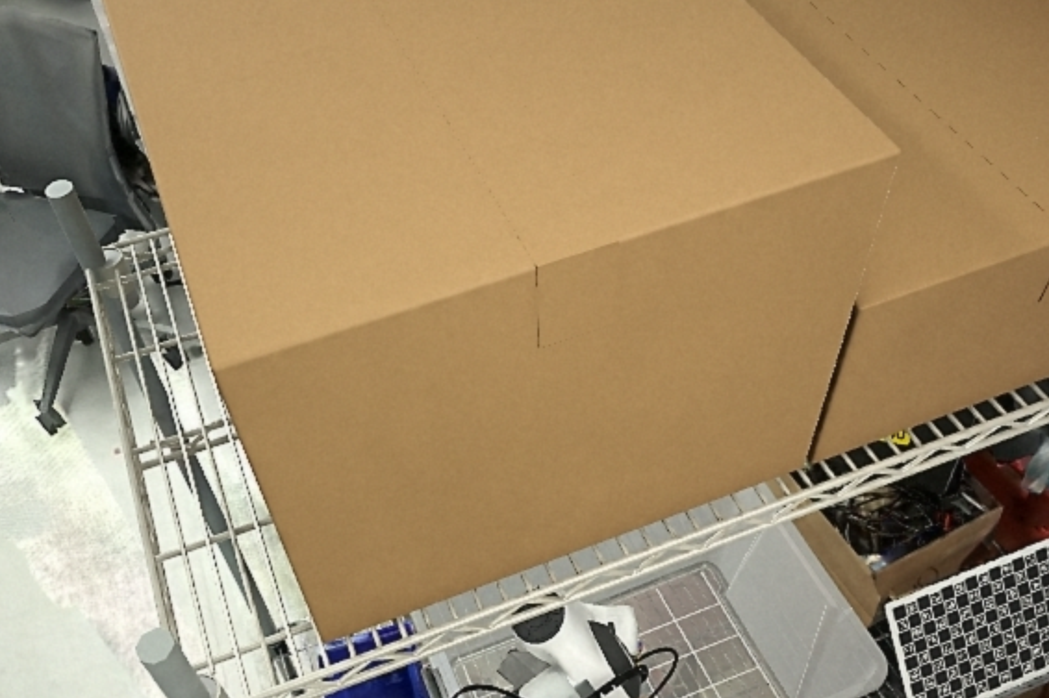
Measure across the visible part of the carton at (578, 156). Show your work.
Actual span ≈ 39.7 cm
Edges: (190, 300), (817, 69)
Span in the image = √((817 - 190)² + (300 - 69)²) = 668 px
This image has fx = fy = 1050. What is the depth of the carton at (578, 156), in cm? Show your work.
Distance from the camera = focal length · actual span / span in the image = 1050 · 39.7 / 668 = 62.4 cm
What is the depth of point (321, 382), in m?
0.559
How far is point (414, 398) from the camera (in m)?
0.597
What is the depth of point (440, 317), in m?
0.555
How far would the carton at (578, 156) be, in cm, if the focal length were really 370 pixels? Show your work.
Distance from the camera = focal length · actual span / span in the image = 370 · 39.7 / 668 = 22.0 cm
